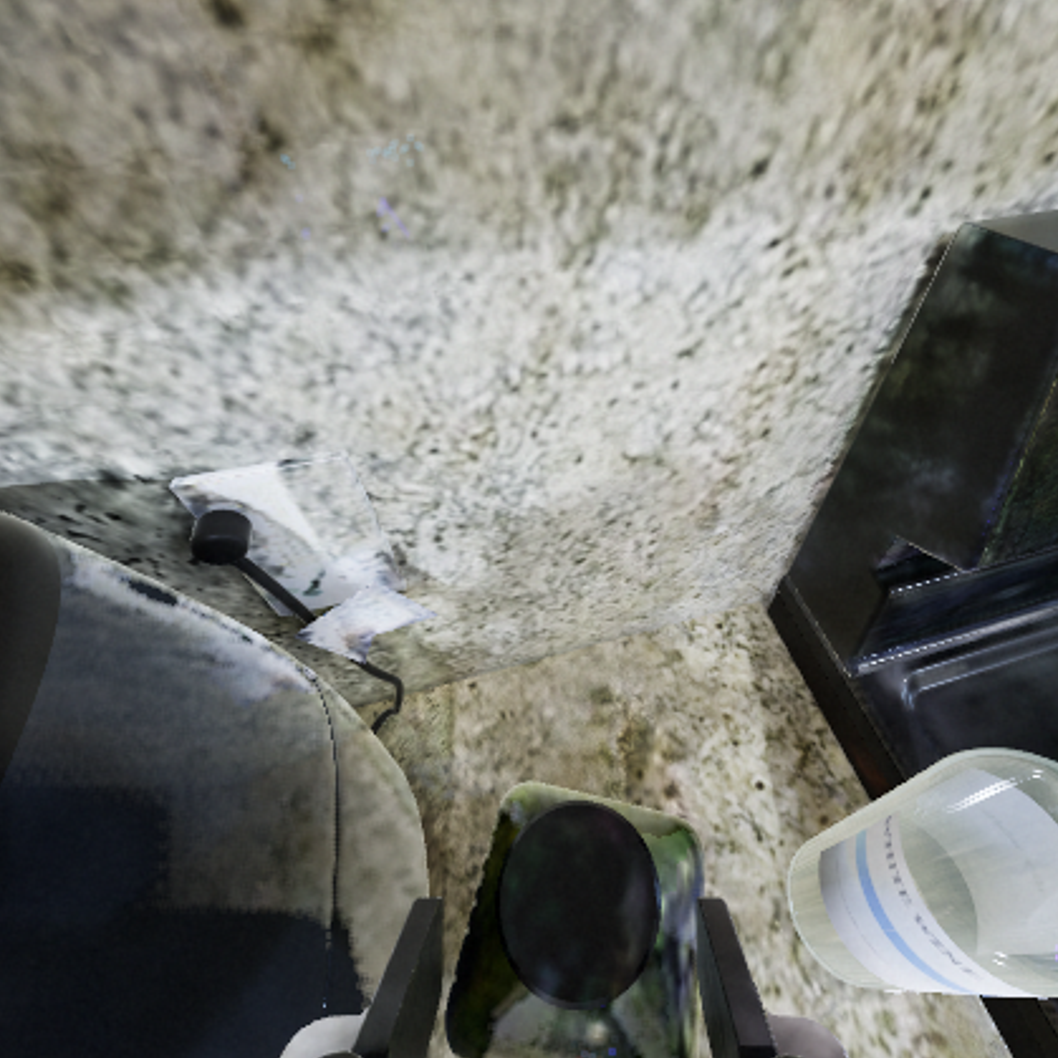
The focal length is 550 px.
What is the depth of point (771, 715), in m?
0.417
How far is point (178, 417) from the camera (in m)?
0.211
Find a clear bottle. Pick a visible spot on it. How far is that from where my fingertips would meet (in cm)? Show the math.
Where the fingertips would meet: pixel (569, 925), depth ~ 13.1 cm
Clear bottle: pixel (1046, 915), depth ~ 16.8 cm
Forward = object depth - fingertip depth = 16.8 - 13.1 = 3.7 cm
Right of the fingertips ~ 14.6 cm
Down from the fingertips ~ 2.7 cm
Straight-line distance = sqrt(forward**2 + right**2 + down**2) = sqrt(3.7**2 + 14.6**2 + 2.7**2) = 15.3 cm
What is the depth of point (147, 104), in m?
0.145
